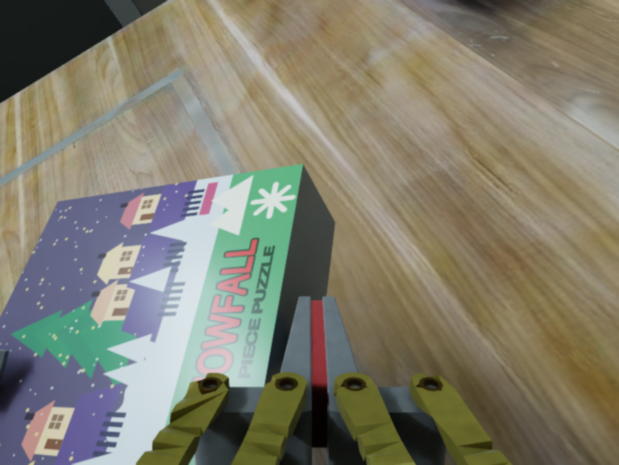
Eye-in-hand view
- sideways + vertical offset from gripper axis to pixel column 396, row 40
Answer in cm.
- 9.2 cm to the right / 13.1 cm up
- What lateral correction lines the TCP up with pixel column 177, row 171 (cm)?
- 14.7 cm to the left
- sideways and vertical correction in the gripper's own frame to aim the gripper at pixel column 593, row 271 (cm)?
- 18.7 cm to the right / 3.2 cm down
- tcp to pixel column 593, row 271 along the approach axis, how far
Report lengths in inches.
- 5.4 in
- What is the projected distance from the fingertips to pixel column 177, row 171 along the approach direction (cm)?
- 36.8 cm
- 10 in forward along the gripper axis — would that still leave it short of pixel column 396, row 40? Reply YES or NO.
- YES
